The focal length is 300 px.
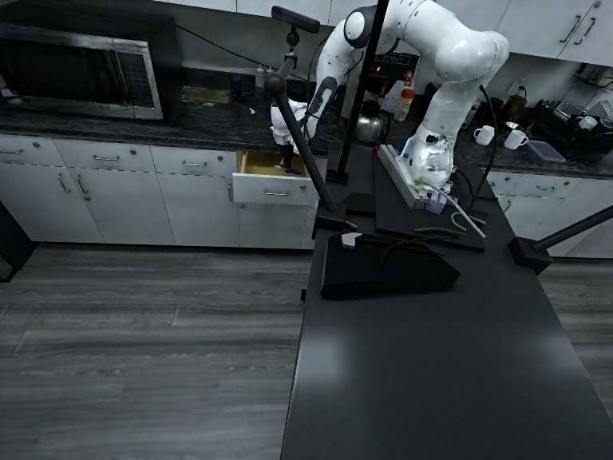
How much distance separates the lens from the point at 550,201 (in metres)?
1.86

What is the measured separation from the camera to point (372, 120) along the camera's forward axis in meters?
1.48

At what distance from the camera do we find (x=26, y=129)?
1.28 metres

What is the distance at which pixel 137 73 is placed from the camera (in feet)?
4.16

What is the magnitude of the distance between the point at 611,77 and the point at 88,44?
8.923ft

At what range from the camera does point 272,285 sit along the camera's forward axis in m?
1.90

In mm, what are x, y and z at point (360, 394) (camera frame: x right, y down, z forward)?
(97, 297, 533)

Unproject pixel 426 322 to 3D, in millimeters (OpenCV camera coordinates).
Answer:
(266, 204, 655)

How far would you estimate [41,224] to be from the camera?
5.495 ft

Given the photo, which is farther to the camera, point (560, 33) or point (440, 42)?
point (560, 33)

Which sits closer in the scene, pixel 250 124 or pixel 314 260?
pixel 314 260

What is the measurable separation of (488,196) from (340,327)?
776mm

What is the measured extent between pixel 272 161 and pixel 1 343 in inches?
63.75

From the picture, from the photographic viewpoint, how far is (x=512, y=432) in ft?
1.71

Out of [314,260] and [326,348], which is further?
[314,260]

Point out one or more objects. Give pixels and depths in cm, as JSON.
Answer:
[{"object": "microwave", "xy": [65, 45], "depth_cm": 117.6}, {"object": "cabinet door", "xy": [45, 189], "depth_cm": 151.5}, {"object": "drawer", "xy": [83, 148], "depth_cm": 137.3}]

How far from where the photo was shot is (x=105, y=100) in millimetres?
1337

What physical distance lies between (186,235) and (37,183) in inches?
29.44
